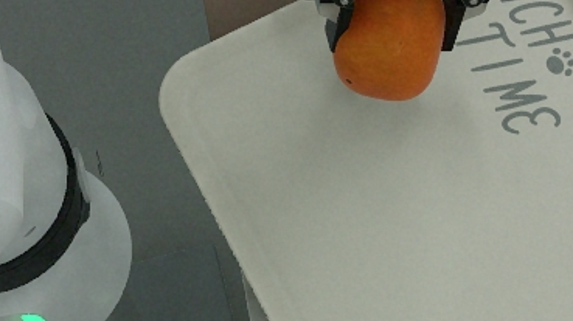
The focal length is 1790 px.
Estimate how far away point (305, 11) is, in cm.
108.9
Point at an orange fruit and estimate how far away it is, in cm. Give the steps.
Location: (378, 53)
Edge pixels: (351, 20), (439, 54)
Span in the image = √((439 - 351)² + (54 - 20)²) = 94 px
True span ≈ 5.5 cm
Depth = focal length · true span / span in the image = 1790 · 5.5 / 94 = 104.7 cm
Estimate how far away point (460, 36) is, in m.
1.09
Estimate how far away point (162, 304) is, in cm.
183.2
